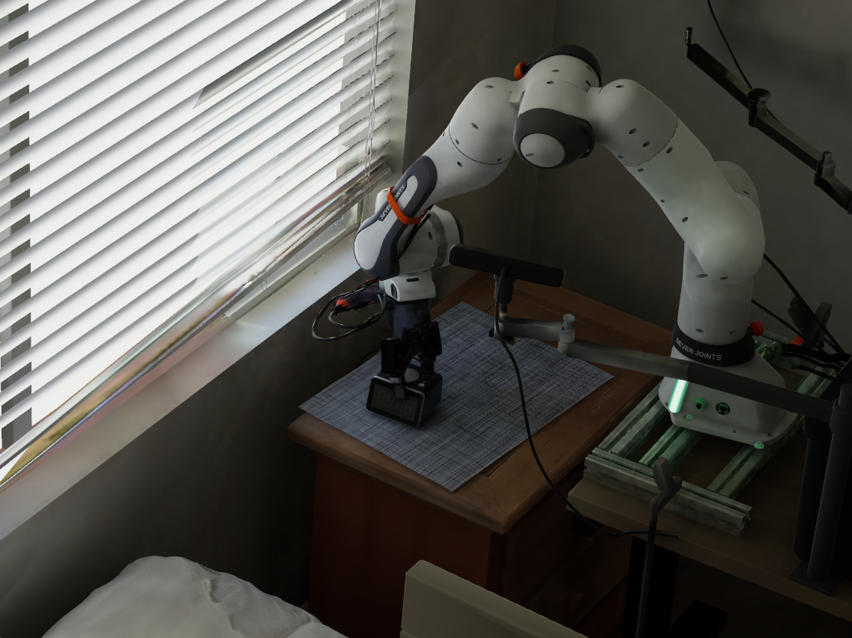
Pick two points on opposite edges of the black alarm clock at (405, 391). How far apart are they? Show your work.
Real span ≈ 10.0 cm
Edge pixels: (395, 419), (415, 365)
Apparent span = √((415 - 395)² + (419 - 365)²) = 58 px
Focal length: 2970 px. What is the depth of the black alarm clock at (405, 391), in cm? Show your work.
Depth = focal length · real span / apparent span = 2970 · 10.0 / 58 = 512.1 cm
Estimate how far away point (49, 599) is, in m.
4.63
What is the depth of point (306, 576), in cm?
538.1
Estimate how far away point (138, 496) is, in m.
4.75
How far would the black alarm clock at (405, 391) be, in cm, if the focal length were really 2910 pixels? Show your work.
Depth = focal length · real span / apparent span = 2910 · 10.0 / 58 = 501.7 cm
